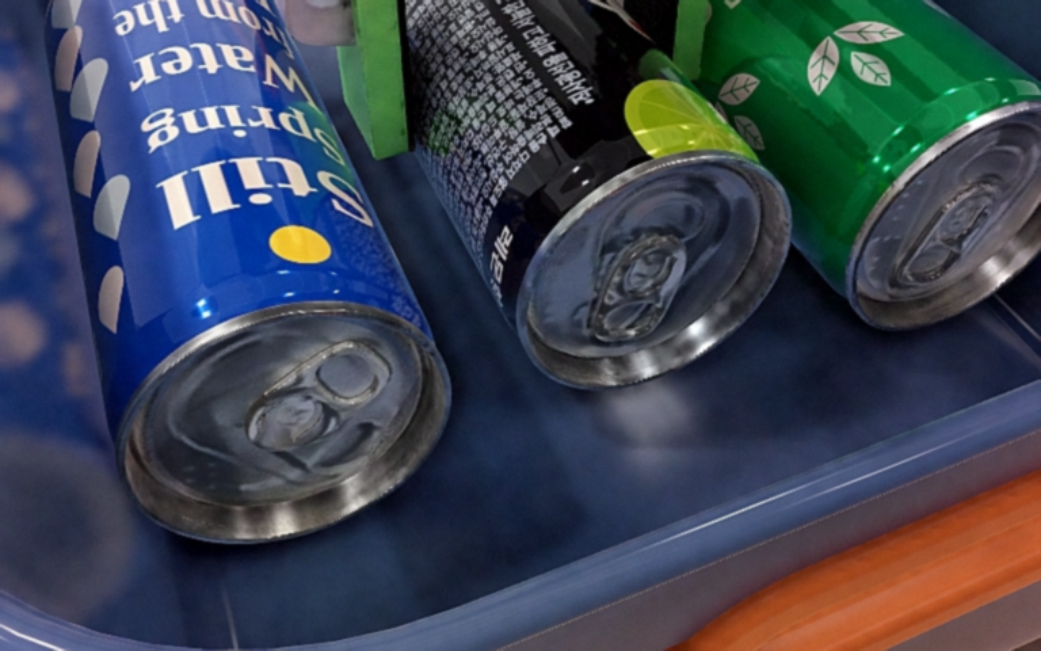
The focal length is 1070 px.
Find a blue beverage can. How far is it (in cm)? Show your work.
Pixel: (222, 385)
Edge pixels: (84, 283), (384, 233)
Size in the image = √((384 - 84)² + (283 - 233)²) = 304 px
True size ≈ 4.9 cm
Depth = focal length · true size / size in the image = 1070 · 4.9 / 304 = 17.2 cm
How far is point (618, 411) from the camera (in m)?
0.202
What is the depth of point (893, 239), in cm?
19.9
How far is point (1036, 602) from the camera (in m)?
0.145
